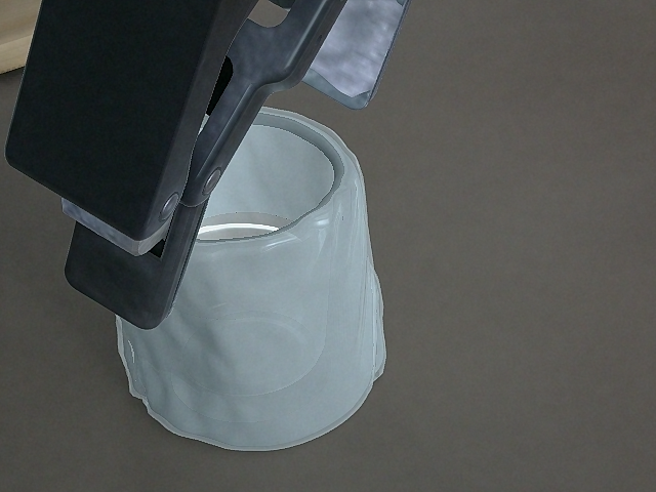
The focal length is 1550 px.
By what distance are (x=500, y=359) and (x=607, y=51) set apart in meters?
0.156

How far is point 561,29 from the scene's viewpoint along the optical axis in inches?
20.04

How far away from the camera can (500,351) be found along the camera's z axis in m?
0.378

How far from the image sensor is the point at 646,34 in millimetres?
503

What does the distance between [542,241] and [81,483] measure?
0.141 meters

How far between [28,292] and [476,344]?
120 millimetres

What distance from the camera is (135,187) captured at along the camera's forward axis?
0.241 m

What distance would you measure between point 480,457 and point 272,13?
22.8 centimetres

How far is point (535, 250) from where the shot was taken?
41.1 centimetres

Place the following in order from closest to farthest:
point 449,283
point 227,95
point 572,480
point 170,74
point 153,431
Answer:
1. point 170,74
2. point 227,95
3. point 572,480
4. point 153,431
5. point 449,283

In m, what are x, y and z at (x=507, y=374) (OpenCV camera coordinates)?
(0.043, 0.031, 0.371)

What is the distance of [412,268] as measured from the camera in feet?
1.338

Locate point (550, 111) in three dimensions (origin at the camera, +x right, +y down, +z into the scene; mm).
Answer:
(67, -41, 467)

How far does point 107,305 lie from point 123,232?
0.055 metres

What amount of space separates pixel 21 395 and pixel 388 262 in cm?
10.2

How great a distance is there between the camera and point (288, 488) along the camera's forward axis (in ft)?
1.131

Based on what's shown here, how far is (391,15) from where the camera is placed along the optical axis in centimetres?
34.6

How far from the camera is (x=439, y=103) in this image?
1.560ft

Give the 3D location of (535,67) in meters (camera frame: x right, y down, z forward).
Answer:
(0.066, -0.056, 0.490)

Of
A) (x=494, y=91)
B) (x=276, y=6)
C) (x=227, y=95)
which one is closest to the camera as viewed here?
(x=227, y=95)

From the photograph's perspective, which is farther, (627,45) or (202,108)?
(627,45)

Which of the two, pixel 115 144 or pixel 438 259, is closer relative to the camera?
pixel 115 144

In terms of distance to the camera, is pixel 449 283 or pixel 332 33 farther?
pixel 449 283
